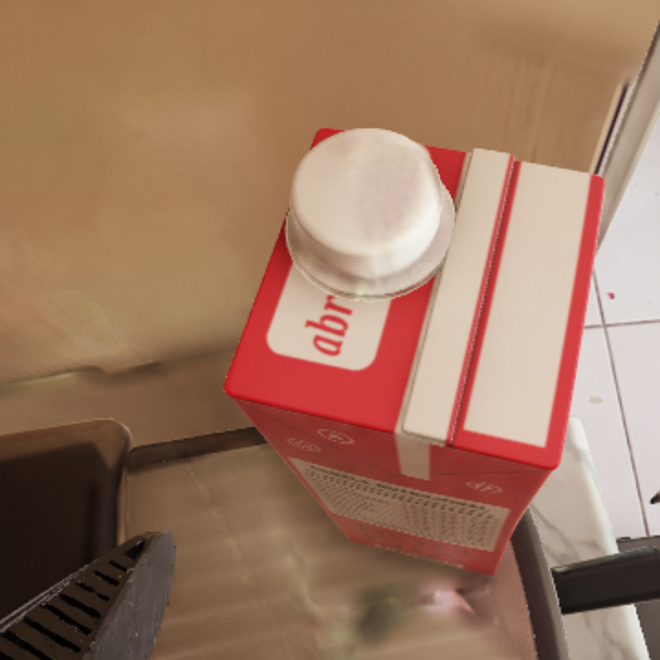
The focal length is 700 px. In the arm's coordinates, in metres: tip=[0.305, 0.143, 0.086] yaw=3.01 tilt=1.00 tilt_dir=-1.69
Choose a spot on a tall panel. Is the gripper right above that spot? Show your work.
Tall panel: pixel (657, 92)
Where the gripper would land: (420, 538)
Gap right in the picture ≈ 0.092 m
Gap up in the picture ≈ 0.158 m
Picture right, in the arm's axes = (cos(yaw), sin(yaw)) = (cos(3.01), sin(3.01)) = (-0.991, 0.131)
Picture up, in the arm's axes = (-sin(yaw), cos(yaw)) = (-0.131, -0.991)
Move = gap right · picture right + gap up · picture up = 0.092 · (-0.991, 0.131) + 0.158 · (-0.131, -0.991) = (-0.112, -0.145) m
Target = tip + move = (0.305, 0.143) + (-0.112, -0.145) = (0.193, -0.002) m
Distance to move = √((-0.112)² + (-0.145)²) = 0.183 m
Lined up (within 0.02 m)? 0.183 ≥ 0.02, so no
